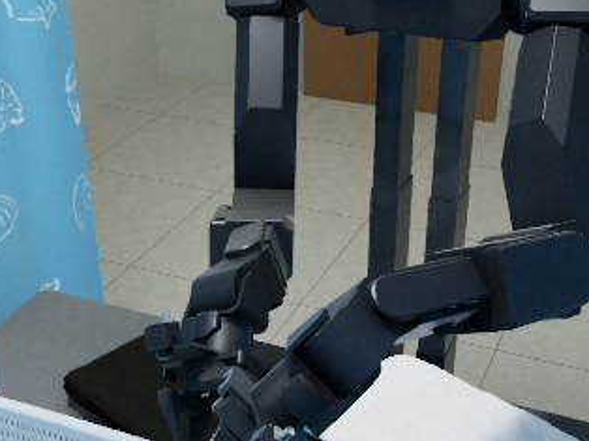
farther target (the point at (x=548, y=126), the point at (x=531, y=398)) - the point at (x=531, y=398)
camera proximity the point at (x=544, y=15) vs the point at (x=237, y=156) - the point at (x=544, y=15)
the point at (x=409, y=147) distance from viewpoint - 1.5 meters
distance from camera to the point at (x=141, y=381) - 1.2 meters
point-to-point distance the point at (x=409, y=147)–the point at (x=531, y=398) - 1.2 meters
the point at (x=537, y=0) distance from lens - 1.1 meters
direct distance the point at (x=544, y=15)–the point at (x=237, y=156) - 0.4 meters
